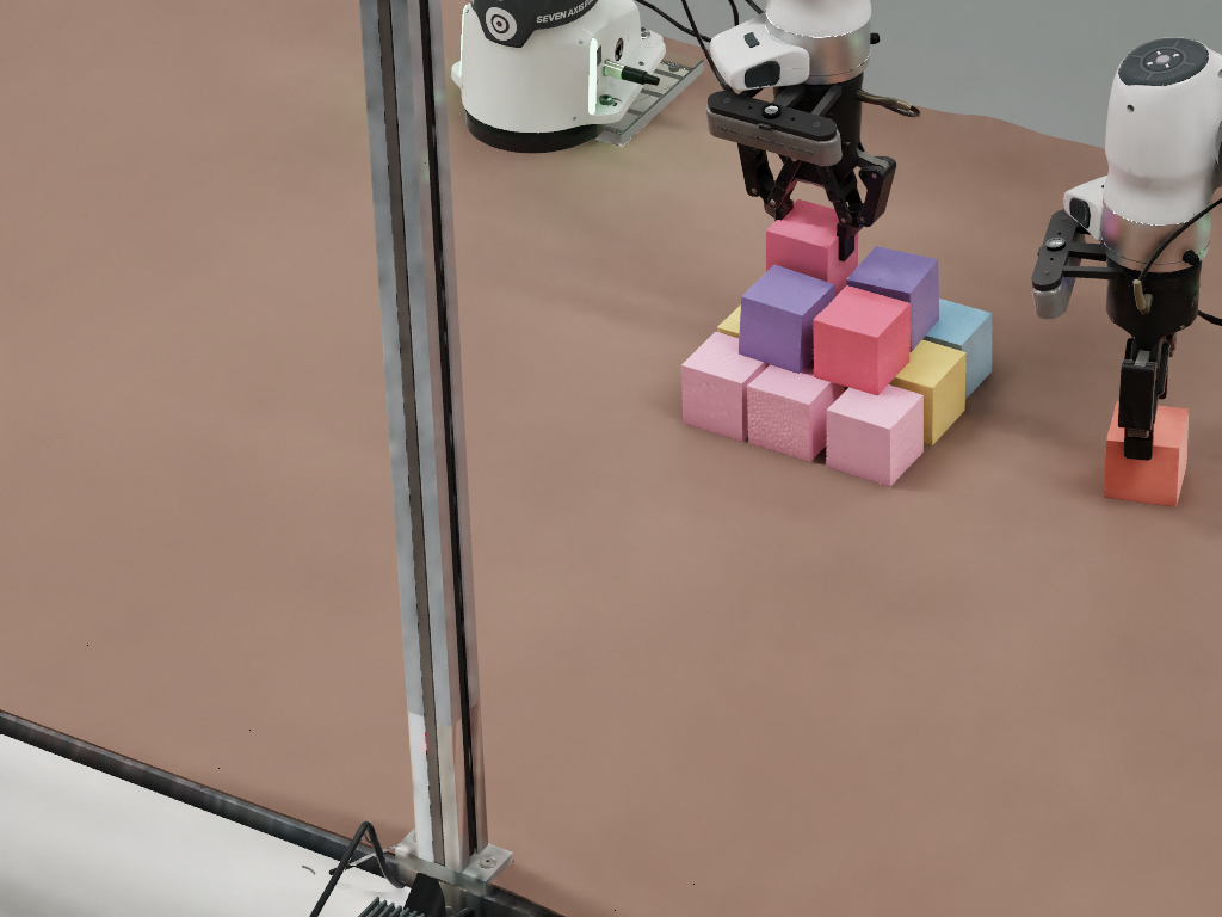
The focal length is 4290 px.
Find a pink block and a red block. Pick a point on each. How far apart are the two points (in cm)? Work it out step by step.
Pink block: pixel (866, 450), depth ≈ 361.7 cm
Red block: pixel (878, 351), depth ≈ 360.9 cm
Gap across the image ≈ 8.4 cm
Depth gap = 361.7 - 360.9 = 0.8 cm
Distance = √(gap across the image² + depth gap²) = √(8.4² + 0.8²) = 8.4 cm
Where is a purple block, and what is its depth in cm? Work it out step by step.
Pixel: (788, 346)
Opposite edges: (766, 362), (796, 272)
Size in the image = √((796 - 766)² + (362 - 272)²) = 95 px
True size ≈ 8.2 cm
Distance from the camera = focal length × true size / size in the image = 4290 × 8.2 / 95 = 370.3 cm
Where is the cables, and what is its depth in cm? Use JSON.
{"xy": [316, 909], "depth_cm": 311.3}
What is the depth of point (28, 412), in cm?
375.5
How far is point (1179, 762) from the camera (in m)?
3.309
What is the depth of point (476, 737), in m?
3.165
